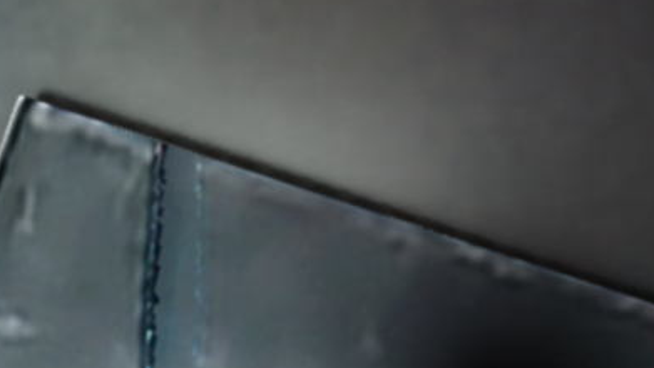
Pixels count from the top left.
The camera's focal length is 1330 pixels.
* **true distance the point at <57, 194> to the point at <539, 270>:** 0.071 m
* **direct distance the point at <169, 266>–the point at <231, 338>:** 0.014 m
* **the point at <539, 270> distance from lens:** 0.195 m
